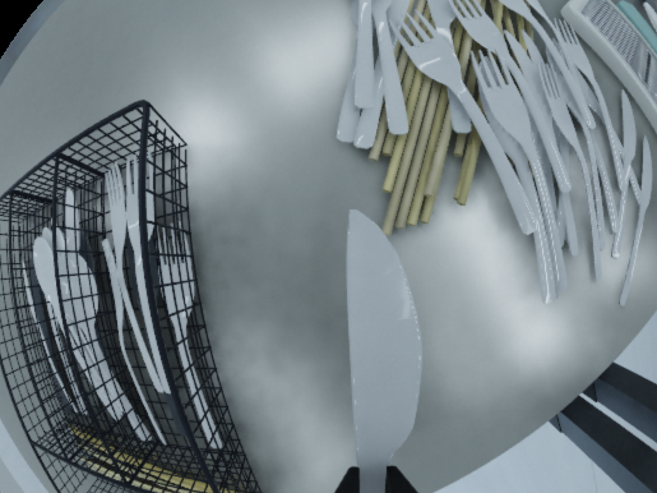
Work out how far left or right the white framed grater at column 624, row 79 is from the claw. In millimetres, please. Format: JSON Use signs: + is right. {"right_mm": 240}
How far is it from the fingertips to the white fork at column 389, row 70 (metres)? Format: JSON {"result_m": 0.196}
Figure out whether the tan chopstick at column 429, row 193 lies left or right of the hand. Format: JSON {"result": "right"}
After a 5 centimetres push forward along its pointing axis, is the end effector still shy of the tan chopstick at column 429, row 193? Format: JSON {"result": true}
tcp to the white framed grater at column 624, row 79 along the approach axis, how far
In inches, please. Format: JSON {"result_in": 3.5}
